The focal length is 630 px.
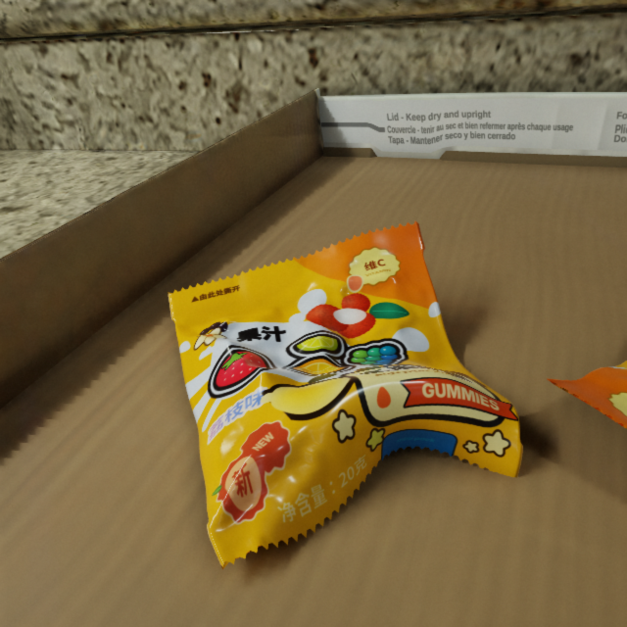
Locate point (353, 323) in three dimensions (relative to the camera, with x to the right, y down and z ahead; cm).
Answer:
(1.3, 0.3, 19.9)

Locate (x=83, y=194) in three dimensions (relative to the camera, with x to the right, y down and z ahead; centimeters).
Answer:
(-14.1, -7.3, 38.9)

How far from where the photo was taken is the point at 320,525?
0.144m

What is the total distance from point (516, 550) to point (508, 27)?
32.4 cm

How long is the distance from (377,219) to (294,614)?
215 mm

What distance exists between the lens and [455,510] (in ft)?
0.475

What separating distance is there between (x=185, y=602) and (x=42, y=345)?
0.111 m

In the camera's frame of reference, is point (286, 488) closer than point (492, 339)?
Yes

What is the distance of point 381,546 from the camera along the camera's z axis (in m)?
0.138

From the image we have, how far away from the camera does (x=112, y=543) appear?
0.471ft

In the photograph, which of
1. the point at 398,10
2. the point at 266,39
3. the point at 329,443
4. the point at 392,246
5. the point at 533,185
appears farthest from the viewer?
the point at 266,39

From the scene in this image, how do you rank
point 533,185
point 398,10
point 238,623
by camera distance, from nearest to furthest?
point 238,623 → point 533,185 → point 398,10

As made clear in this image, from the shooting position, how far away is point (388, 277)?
204 mm

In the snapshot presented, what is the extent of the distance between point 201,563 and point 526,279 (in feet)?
0.541

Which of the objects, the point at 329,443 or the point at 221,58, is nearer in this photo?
the point at 329,443

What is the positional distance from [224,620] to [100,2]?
412 mm

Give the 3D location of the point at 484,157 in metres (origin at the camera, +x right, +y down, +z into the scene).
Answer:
(0.103, -0.094, 0.382)

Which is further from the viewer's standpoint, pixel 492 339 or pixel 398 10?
pixel 398 10

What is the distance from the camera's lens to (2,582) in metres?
0.136

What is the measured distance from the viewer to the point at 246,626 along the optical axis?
0.123 meters

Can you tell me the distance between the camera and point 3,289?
19.4 cm

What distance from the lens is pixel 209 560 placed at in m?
0.137
